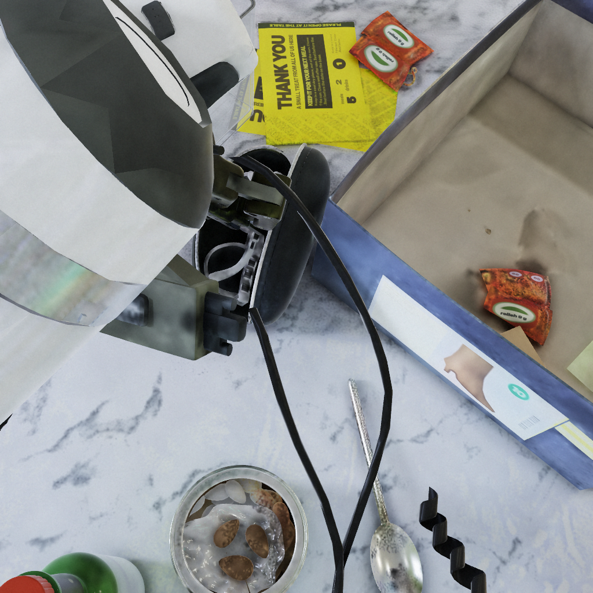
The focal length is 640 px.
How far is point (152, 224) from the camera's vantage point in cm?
17.8

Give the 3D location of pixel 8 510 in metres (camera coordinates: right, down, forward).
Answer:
(-0.206, 0.153, 0.457)

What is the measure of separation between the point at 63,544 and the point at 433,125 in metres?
0.437

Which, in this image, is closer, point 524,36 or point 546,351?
point 546,351

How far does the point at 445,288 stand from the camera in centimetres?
54.1

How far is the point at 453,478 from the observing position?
48.1 cm

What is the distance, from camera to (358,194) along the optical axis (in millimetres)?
498

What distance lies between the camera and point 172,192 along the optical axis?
0.178 meters

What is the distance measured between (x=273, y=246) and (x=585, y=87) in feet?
1.151

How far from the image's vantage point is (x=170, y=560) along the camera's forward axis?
0.448 meters

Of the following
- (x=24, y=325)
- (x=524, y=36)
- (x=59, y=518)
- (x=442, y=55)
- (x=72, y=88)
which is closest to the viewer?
(x=72, y=88)

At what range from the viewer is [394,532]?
0.459 m

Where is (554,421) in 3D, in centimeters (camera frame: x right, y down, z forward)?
(17.3, 8.4, 42.8)

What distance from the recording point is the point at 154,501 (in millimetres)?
464

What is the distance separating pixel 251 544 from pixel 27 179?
0.320m

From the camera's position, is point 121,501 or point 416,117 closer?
point 121,501

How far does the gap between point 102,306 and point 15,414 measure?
0.341 meters
